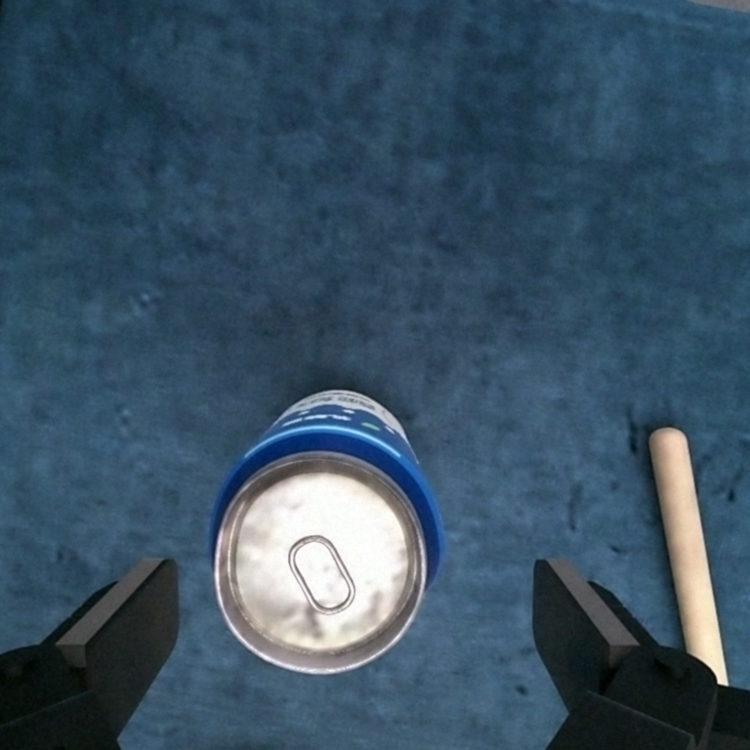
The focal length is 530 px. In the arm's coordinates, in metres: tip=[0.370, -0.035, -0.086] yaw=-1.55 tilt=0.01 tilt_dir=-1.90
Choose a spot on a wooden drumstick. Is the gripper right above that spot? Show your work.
Wooden drumstick: pixel (684, 515)
Where the gripper would land: (356, 578)
Error right in the image: about 0.144 m
Error up in the image: about -0.019 m, after correcting for the viewing angle (in raw pixels, the point is above the landing spot)
Image right, in the arm's axes = (cos(yaw), sin(yaw)) = (cos(-1.55), sin(-1.55)) = (0.021, -1.000)
Image up, in the arm's axes = (-sin(yaw), cos(yaw)) = (1.000, 0.021)
Move = error right * image right + error up * image up = 0.144 * (0.021, -1.000) + (-0.019) * (1.000, 0.021) = (-0.016, -0.144) m
Goal = tip + move = (0.370, -0.035) + (-0.016, -0.144) = (0.354, -0.179) m
Distance to move = sqrt((-0.016)^2 + (-0.144)^2) = 0.145 m
Lined up (within 0.02 m)? 0.145 >= 0.02, so no
